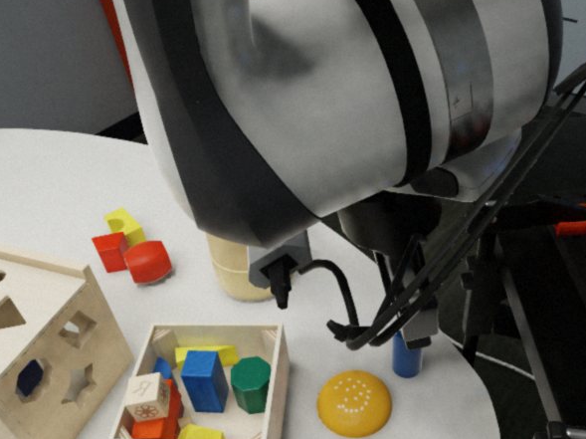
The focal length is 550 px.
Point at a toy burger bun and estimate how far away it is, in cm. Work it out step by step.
Location: (369, 406)
Edges: (329, 379), (380, 429)
Size in pixels = √((380 − 329)² + (429 − 379)²) = 71 px
Actual size ≈ 6.8 cm
Depth = focal length × actual size ÷ size in pixels = 550 × 6.8 ÷ 71 = 52.7 cm
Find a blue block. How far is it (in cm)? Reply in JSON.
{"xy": [204, 370], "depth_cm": 49.2}
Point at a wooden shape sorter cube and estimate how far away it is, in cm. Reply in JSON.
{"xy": [17, 305], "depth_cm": 48.4}
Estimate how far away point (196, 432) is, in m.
0.474
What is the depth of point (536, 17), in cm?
20.6
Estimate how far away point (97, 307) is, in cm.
51.9
